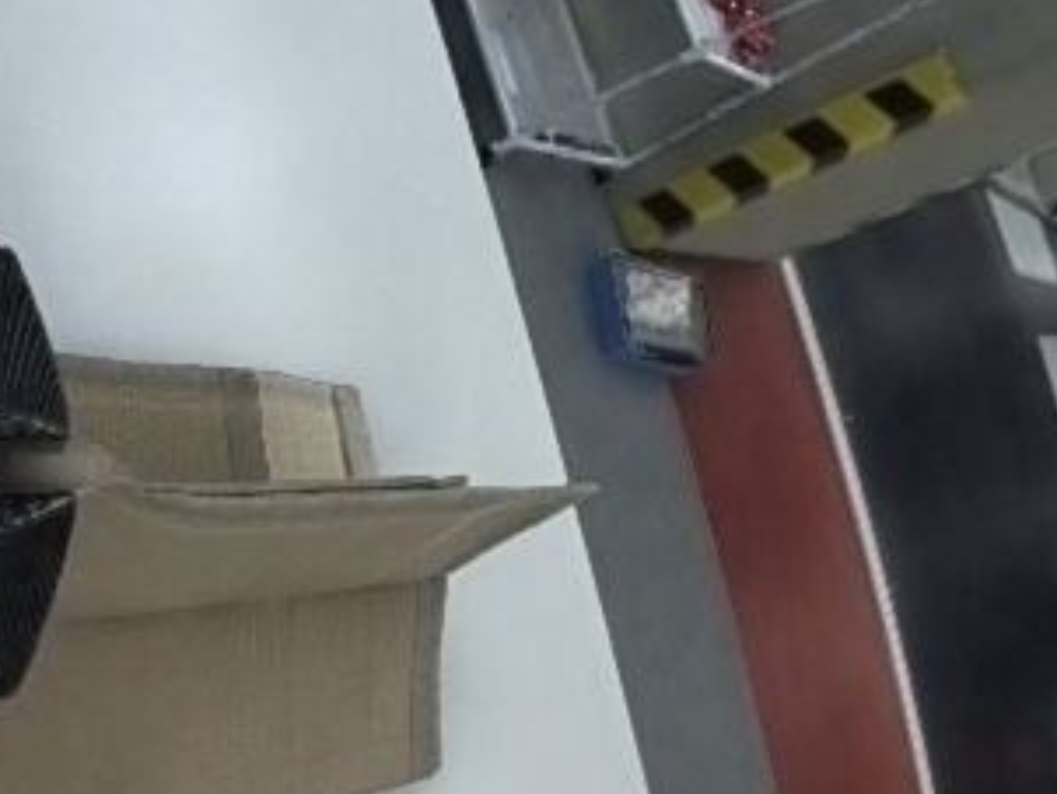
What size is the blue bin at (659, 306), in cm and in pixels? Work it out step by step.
Physical size ≈ 23.2 cm
Edge pixels: (644, 262), (662, 373)
Apparent size = sqrt((662 - 644)^2 + (373 - 262)^2) = 112 px
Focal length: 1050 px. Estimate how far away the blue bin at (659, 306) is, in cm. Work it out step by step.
Depth = focal length * physical size / apparent size = 1050 * 23.2 / 112 = 217.5 cm
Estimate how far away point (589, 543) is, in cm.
184.2
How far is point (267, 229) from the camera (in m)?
0.422
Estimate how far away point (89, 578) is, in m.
0.250
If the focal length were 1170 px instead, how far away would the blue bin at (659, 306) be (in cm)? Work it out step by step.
Depth = focal length * physical size / apparent size = 1170 * 23.2 / 112 = 242.4 cm
